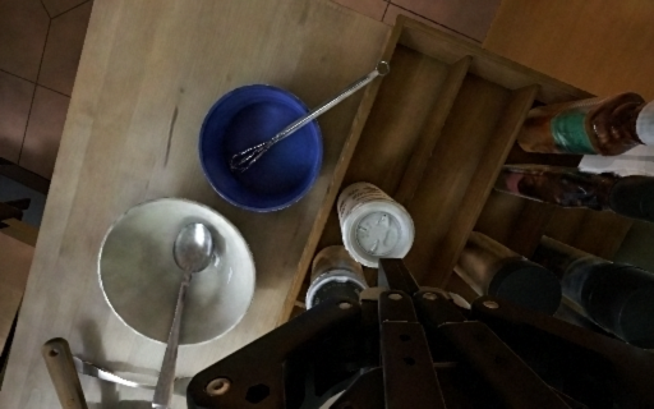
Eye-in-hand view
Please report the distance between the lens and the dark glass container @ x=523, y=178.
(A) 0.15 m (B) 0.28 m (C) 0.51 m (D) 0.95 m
(B)
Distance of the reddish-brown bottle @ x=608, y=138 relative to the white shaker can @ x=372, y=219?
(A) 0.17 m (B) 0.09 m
(A)
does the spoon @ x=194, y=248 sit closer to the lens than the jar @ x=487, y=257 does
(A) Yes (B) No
(B)
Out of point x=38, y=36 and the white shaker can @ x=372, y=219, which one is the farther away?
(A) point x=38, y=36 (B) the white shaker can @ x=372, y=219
(A)
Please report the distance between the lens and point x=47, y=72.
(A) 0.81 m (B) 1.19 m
(B)
